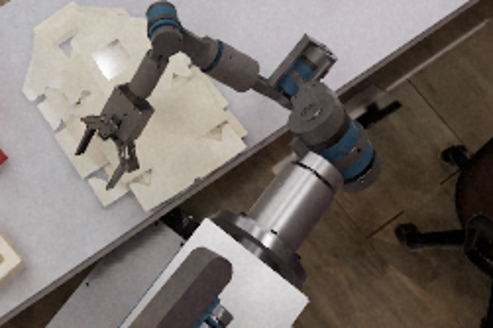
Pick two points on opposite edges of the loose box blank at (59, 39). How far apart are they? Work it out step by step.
Actual span ≈ 22.5 cm
Edges: (29, 86), (78, 11)
Span in the image = √((78 - 29)² + (86 - 11)²) = 90 px
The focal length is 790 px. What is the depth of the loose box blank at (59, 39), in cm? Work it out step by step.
Depth = focal length · actual span / span in the image = 790 · 22.5 / 90 = 197.5 cm
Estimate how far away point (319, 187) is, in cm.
118.5
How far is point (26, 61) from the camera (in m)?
1.916
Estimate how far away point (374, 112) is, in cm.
275.2
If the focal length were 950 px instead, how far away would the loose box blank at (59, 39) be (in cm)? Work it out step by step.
Depth = focal length · actual span / span in the image = 950 · 22.5 / 90 = 237.5 cm
